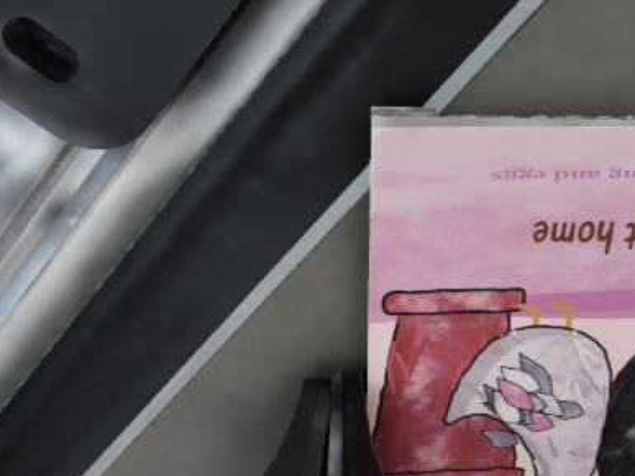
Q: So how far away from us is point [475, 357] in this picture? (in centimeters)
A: Maybe 13.9 centimeters.
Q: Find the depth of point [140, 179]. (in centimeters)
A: Around 12.9 centimeters.
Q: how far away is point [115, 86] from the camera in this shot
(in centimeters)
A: Around 10.2 centimeters.
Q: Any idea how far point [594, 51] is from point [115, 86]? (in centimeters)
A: 8.0 centimeters
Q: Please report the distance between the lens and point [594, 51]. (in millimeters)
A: About 117 millimeters.
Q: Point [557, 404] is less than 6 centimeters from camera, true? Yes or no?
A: no
